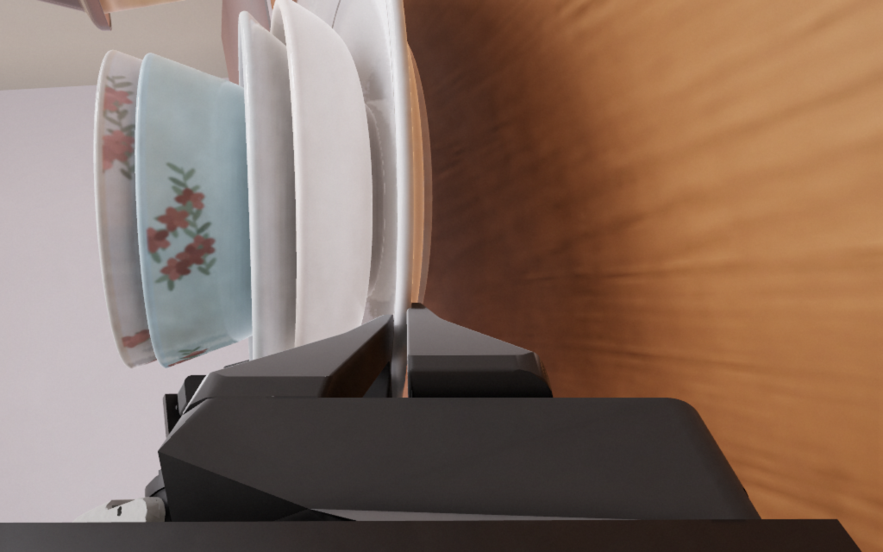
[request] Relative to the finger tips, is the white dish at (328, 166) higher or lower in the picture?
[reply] higher
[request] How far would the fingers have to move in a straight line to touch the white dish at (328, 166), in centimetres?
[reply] 5.5
